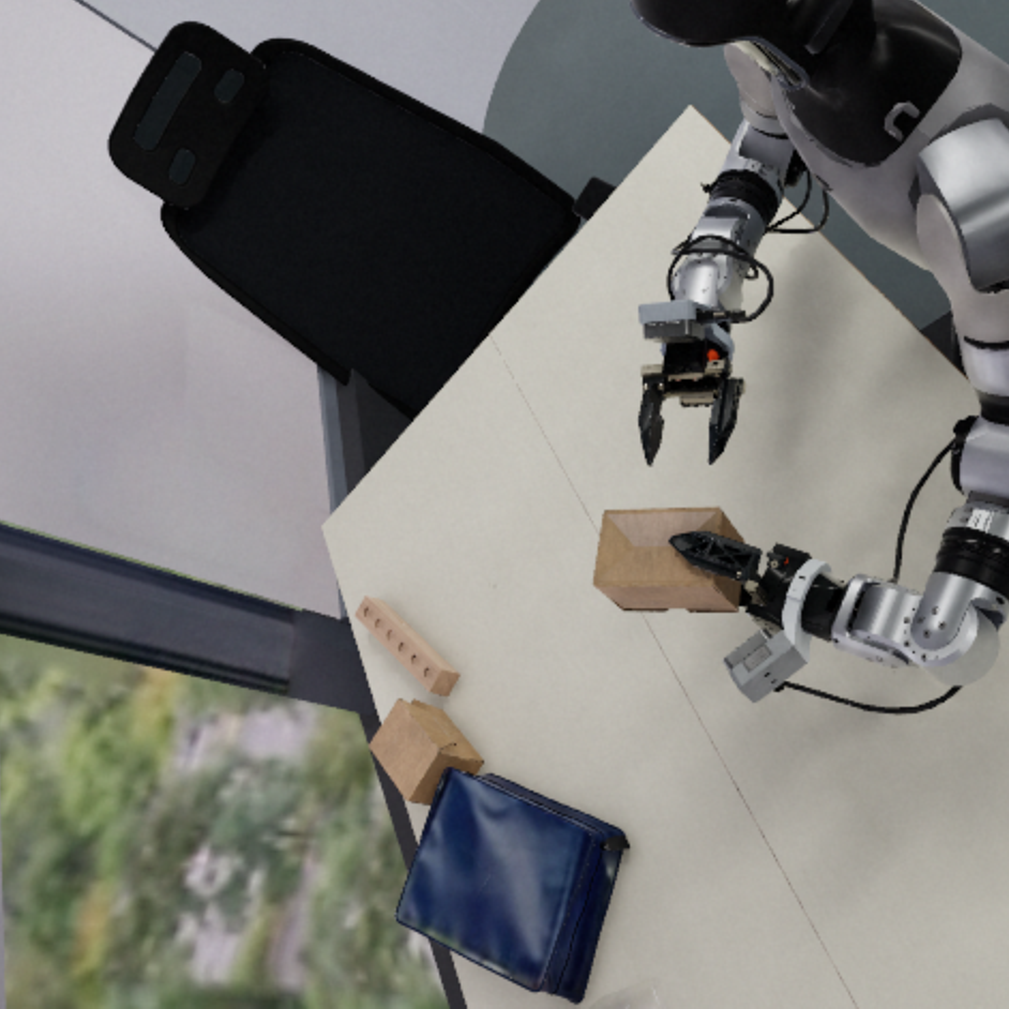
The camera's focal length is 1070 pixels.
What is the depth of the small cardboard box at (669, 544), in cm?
91.0
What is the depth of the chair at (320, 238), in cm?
202.9
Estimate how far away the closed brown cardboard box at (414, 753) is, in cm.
118.6
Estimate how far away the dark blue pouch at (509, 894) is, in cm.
101.1
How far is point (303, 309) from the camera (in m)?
2.104
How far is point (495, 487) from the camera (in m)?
1.333
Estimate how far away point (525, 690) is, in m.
1.185
